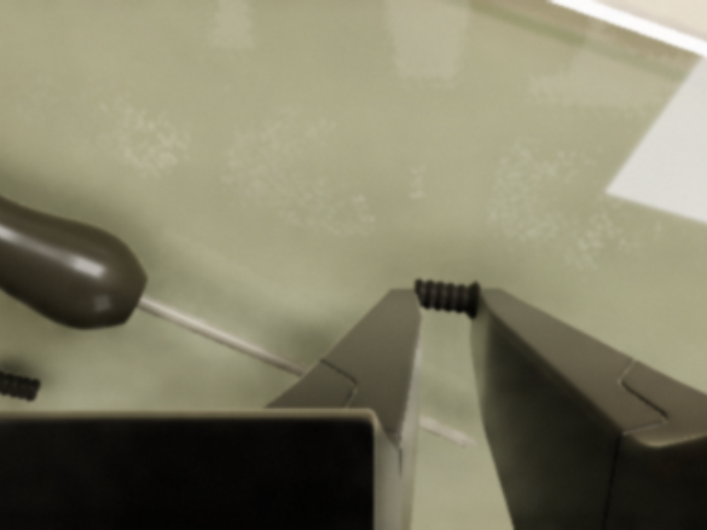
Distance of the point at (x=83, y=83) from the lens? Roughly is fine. approximately 9 centimeters
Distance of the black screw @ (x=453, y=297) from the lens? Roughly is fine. approximately 10 centimeters
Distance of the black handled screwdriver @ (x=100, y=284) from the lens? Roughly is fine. approximately 10 centimeters
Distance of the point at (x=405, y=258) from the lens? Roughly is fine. approximately 12 centimeters
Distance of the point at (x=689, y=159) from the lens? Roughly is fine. approximately 10 centimeters
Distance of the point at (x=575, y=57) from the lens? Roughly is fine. approximately 9 centimeters
